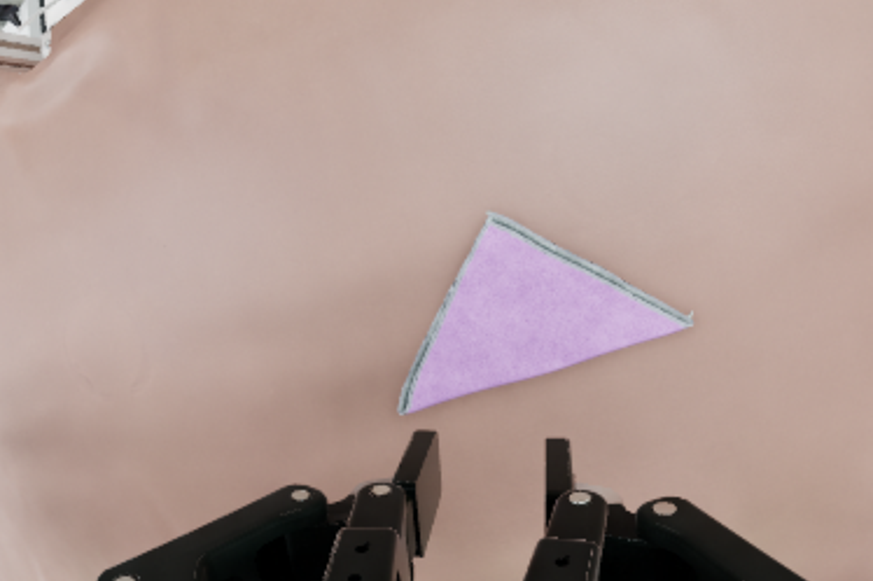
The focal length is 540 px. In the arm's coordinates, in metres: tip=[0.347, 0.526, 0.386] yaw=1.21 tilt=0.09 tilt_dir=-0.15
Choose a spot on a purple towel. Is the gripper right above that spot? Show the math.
Purple towel: at (554, 316)
Spot straight below the gripper: (520, 262)
Offset right in the picture: about 0.032 m
Offset up in the picture: about -0.054 m
Picture right, in the arm's axes = (cos(yaw), sin(yaw)) = (cos(1.21), sin(1.21)) = (0.353, 0.936)
Picture up, in the arm's axes = (-sin(yaw), cos(yaw)) = (-0.936, 0.353)
Move = offset right * picture right + offset up * picture up = 0.032 * (0.353, 0.936) + (-0.054) * (-0.936, 0.353) = (0.062, 0.011) m
Target = tip + move = (0.347, 0.526) + (0.062, 0.011) = (0.409, 0.537) m
Distance to move = sqrt(0.062^2 + 0.011^2) = 0.063 m
Lined up (within 0.02 m)? 0.063 >= 0.02, so no
